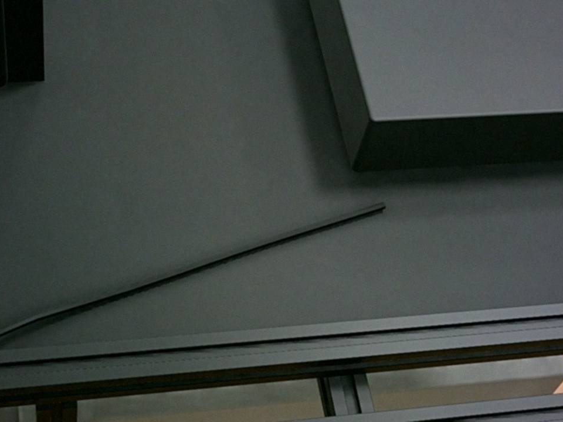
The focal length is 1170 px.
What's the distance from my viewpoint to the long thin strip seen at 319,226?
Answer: 0.915m
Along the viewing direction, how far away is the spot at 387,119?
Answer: 0.903m
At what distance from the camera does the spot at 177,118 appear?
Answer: 0.959m
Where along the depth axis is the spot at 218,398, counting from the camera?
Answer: 1.096m
